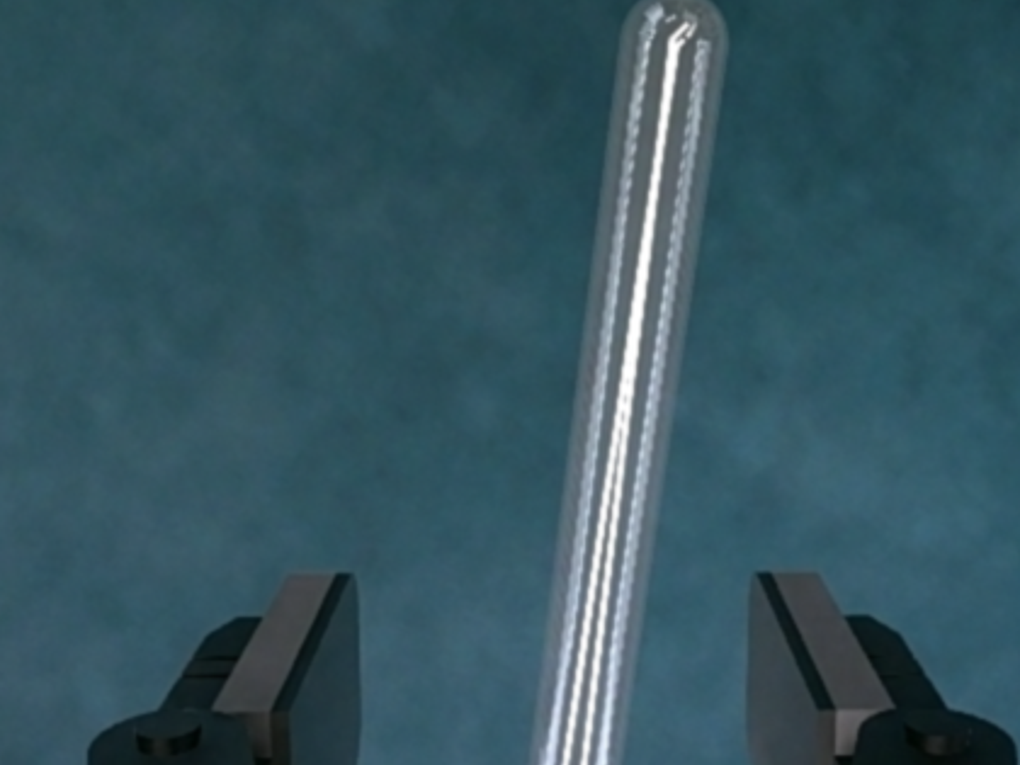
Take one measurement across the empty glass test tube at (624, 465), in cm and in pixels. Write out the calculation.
Physical size ≈ 2.0 cm
Endpoints: (565, 458), (665, 470)
Size in the image = √((665 - 565)² + (470 - 458)²) = 101 px
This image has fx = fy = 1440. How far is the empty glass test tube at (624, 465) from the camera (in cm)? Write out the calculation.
Distance from the camera = focal length · physical size / size in the image = 1440 · 2.0 / 101 = 28.5 cm
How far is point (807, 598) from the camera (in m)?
0.14
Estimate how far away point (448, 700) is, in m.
0.31
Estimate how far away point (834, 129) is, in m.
0.28
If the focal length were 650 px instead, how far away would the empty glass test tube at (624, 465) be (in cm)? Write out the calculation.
Distance from the camera = focal length · physical size / size in the image = 650 · 2.0 / 101 = 12.9 cm
